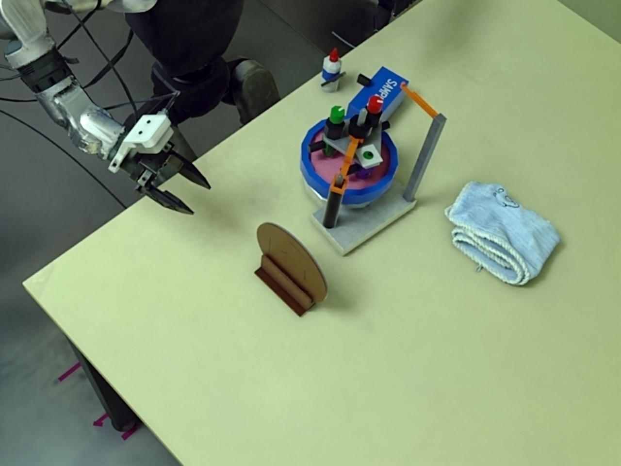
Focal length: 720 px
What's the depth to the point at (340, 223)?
1174 millimetres
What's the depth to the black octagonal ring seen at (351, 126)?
1101 millimetres
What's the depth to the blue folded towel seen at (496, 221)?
1194 millimetres
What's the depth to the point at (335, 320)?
1114 millimetres
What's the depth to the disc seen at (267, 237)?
1068 millimetres
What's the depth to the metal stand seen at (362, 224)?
1177 millimetres
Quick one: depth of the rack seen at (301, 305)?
1112 millimetres
